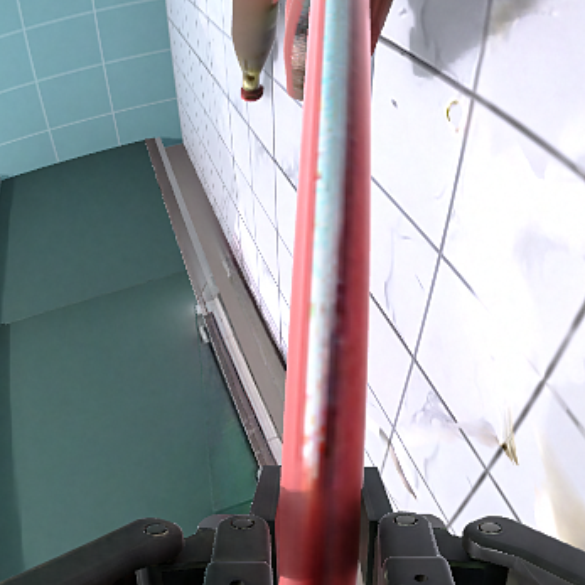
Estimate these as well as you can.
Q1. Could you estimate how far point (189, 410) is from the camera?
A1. 1055 mm

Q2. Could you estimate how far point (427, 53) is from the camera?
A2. 369 mm

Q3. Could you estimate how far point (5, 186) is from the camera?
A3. 1717 mm

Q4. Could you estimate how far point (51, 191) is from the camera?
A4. 1667 mm

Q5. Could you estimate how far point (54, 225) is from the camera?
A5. 1521 mm

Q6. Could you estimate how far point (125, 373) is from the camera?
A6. 1124 mm

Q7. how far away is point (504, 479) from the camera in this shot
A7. 419 mm

